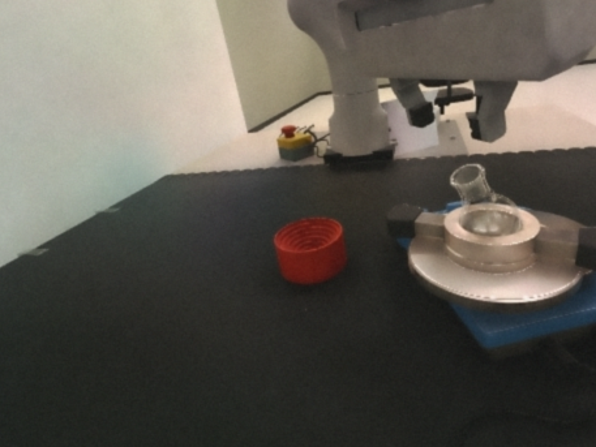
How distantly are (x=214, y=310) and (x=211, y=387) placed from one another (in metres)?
0.118

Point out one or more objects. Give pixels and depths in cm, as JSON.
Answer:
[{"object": "silver metal heating block", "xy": [466, 263], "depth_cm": 28.2}, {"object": "red round flask stand", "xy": [305, 257], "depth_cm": 45.0}, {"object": "clear glass round-bottom flask", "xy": [472, 184], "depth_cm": 25.1}, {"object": "emergency stop box", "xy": [296, 150], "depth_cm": 97.3}]

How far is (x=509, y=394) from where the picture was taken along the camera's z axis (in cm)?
27.7

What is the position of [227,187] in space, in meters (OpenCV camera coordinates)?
(-0.171, -0.092, 0.897)

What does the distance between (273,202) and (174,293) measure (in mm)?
300

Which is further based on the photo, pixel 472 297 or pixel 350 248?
pixel 350 248

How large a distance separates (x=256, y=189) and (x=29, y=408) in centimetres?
55.3

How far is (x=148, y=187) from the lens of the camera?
102.0 cm

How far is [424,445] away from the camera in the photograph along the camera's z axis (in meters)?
0.260

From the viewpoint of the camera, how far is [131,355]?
0.419m

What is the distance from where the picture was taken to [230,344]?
39.9cm

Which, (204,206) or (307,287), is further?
(204,206)

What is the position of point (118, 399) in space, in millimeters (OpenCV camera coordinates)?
(-170, 168, 366)

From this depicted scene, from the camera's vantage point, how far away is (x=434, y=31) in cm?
20.0

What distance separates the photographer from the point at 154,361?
40.1cm

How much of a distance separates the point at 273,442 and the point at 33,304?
45.6 centimetres

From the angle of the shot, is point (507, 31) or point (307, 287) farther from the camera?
point (307, 287)

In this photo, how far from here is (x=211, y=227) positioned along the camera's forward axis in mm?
692
